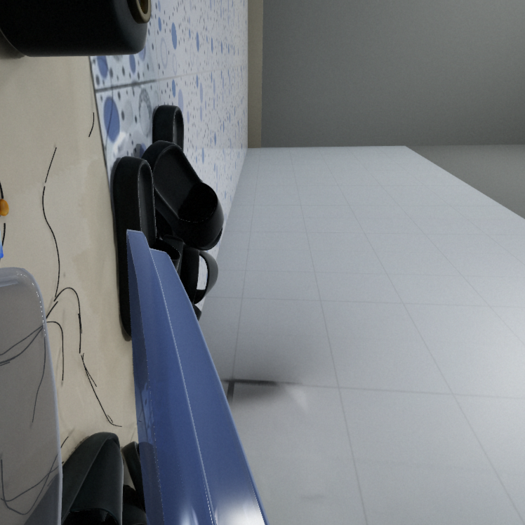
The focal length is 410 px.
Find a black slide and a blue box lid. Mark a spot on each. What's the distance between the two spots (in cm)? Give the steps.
Black slide: pixel (174, 173), depth ≈ 64.0 cm
Blue box lid: pixel (205, 489), depth ≈ 7.2 cm
Gap across the image ≈ 19.8 cm
Depth gap = 64.0 − 7.2 = 56.8 cm
Total distance = √(gap across the image² + depth gap²) = √(19.8² + 56.8²) = 60.2 cm
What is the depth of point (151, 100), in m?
0.69
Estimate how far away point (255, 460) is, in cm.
79.5
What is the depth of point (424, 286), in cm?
138.1
